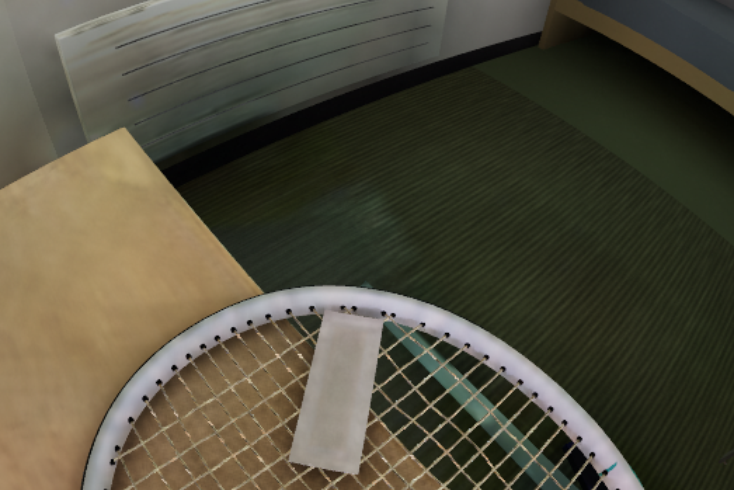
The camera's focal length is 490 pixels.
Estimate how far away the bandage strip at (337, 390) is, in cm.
26.7
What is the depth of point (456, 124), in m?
1.795
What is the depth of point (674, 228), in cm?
151.3
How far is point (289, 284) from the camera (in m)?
1.280
